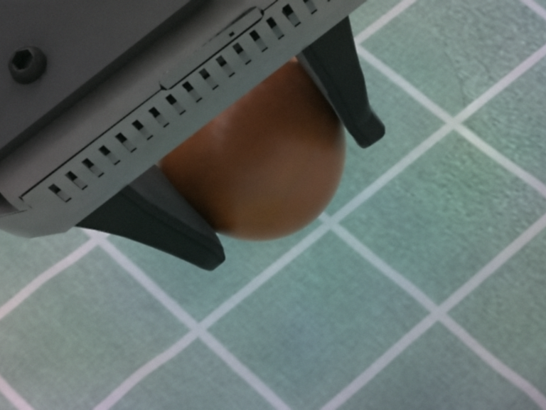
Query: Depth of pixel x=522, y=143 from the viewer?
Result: 510 mm or so.
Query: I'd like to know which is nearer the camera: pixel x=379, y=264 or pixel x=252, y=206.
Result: Pretty sure it's pixel x=252, y=206.
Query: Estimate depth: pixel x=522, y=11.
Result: Somewhere near 538 mm.
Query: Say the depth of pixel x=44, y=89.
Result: About 261 mm.
